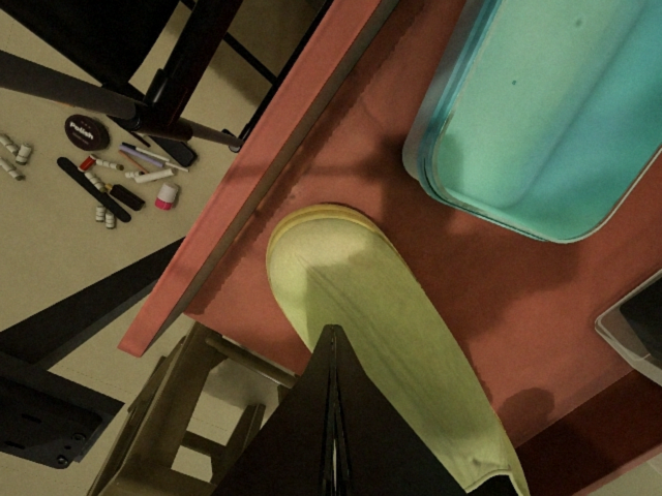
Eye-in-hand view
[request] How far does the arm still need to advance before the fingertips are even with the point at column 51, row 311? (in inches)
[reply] Something like 5.0 inches.
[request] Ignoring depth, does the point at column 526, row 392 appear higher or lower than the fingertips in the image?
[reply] In the image, the point at column 526, row 392 appears lower than the fingertips.
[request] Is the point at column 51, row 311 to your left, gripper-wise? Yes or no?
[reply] Yes
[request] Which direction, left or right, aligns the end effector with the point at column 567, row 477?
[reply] Right, as far as I can tell.
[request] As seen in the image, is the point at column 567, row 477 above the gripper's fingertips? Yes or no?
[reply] No.
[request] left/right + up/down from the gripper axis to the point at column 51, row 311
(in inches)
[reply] Move the gripper 11.7 inches left and 3.5 inches down.
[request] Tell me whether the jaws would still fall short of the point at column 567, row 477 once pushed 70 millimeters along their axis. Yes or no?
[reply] No
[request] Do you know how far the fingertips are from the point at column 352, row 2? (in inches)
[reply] 5.4 inches away.
